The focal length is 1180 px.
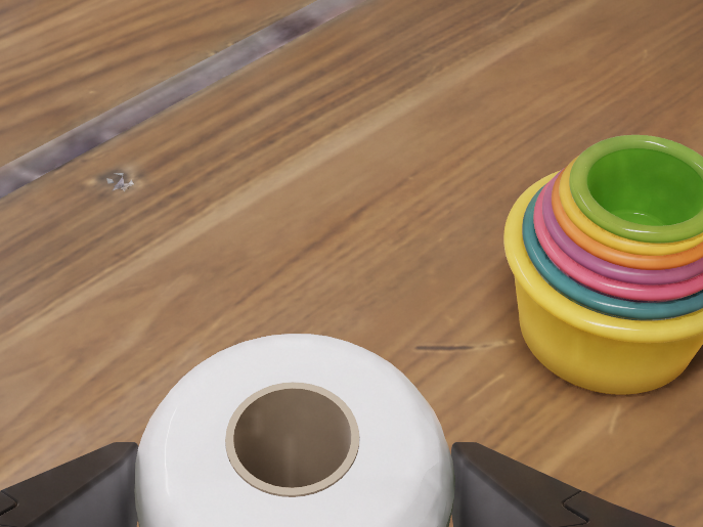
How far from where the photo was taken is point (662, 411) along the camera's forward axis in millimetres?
435

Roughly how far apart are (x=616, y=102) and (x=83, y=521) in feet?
1.46

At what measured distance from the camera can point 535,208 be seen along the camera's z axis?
424mm

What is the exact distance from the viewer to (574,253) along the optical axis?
40.2cm

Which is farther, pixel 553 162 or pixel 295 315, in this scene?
pixel 553 162

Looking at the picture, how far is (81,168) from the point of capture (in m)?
0.52

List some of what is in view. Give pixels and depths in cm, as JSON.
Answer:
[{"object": "green stacking cup", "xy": [653, 169], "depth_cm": 42.4}, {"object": "purple stacking cup", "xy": [616, 270], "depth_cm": 39.6}, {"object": "small yellow stacking cup", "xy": [568, 201], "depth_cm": 40.6}]

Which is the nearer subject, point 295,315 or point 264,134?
point 295,315

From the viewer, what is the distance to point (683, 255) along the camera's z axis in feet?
1.29

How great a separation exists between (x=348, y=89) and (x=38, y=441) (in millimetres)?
231

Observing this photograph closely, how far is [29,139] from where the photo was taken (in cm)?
53.5

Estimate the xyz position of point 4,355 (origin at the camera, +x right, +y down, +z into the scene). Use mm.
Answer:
(-132, 35, 449)

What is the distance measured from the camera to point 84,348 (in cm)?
45.2

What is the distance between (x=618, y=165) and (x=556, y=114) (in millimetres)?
132

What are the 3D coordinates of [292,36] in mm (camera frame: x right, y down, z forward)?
(-30, -114, 591)

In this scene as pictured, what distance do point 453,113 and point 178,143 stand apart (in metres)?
0.13

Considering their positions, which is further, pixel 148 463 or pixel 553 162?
pixel 553 162

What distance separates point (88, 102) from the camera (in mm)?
553
